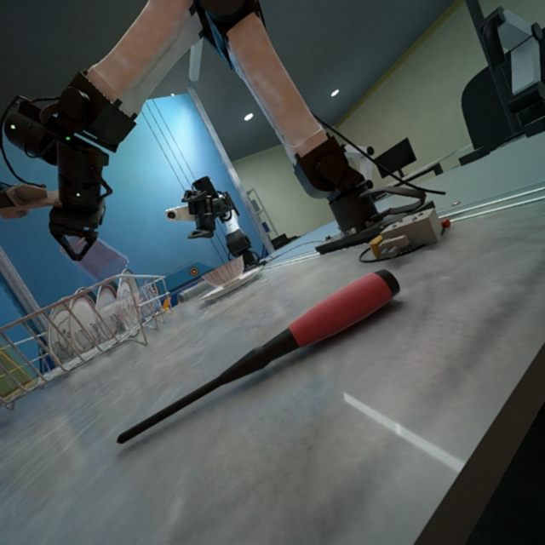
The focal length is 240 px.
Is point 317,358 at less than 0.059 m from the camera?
nope
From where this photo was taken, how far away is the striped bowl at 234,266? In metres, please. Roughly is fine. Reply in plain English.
0.54 m or so.
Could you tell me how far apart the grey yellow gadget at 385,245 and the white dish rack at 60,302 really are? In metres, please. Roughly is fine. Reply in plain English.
Somewhere around 0.40 m.
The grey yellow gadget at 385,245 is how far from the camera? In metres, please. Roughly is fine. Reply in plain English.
0.19 m from the camera.
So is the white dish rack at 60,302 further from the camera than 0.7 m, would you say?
nope
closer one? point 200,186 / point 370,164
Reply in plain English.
Pretty sure it's point 200,186.
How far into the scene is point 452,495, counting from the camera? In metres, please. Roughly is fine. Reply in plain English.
Estimated at 0.05 m.
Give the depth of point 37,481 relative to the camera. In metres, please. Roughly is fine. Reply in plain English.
Around 0.13 m.
